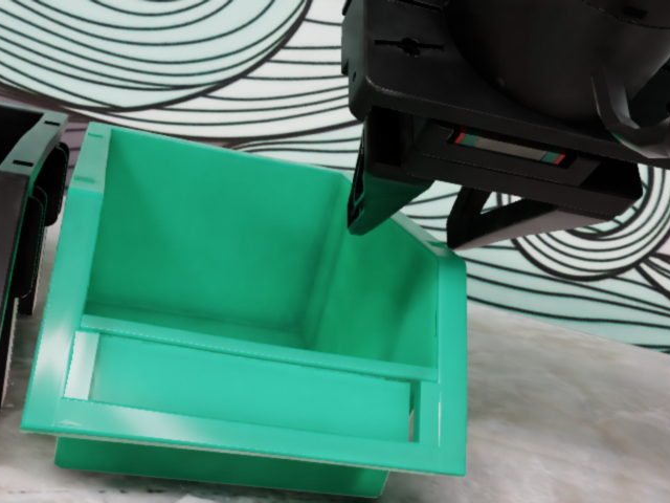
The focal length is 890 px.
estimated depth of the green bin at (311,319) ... 39.5 centimeters
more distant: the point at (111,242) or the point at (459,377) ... The point at (111,242)
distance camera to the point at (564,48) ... 20.3 centimeters
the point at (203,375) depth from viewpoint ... 23.9 centimeters
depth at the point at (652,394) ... 44.6 centimeters
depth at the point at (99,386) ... 22.8 centimeters
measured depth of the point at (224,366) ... 24.2 centimeters
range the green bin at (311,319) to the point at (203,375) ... 15.9 centimeters
